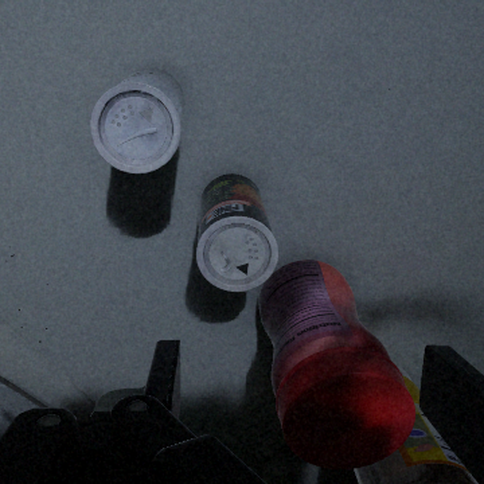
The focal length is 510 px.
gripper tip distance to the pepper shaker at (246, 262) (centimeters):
10.3
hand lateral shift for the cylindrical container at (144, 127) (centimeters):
left by 5.9
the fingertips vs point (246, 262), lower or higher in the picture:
lower
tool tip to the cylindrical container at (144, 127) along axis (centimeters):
8.8
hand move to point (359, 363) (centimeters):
right by 4.5, down by 3.9, forward by 7.8
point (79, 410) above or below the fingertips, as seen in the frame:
below
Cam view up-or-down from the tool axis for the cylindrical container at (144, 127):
up
